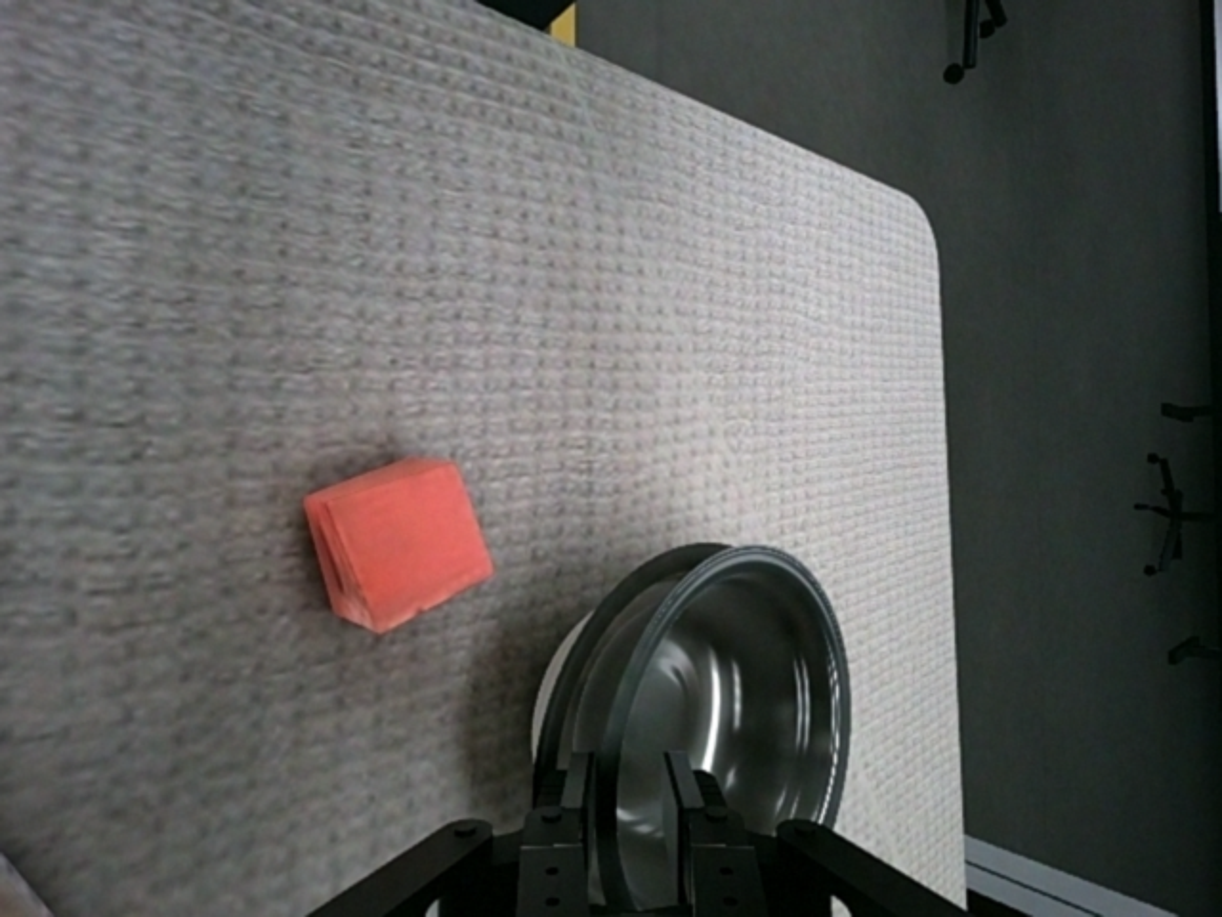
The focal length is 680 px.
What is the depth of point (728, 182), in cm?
31.9
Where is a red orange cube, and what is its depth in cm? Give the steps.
Pixel: (403, 533)
Edges: (322, 571), (475, 516)
Size in the image = √((475 − 322)² + (571 − 516)²) = 163 px
Actual size ≈ 4.6 cm
Depth = focal length × actual size ÷ size in the image = 680 × 4.6 ÷ 163 = 19.2 cm
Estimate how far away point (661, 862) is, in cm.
23.6
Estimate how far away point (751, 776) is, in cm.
26.4
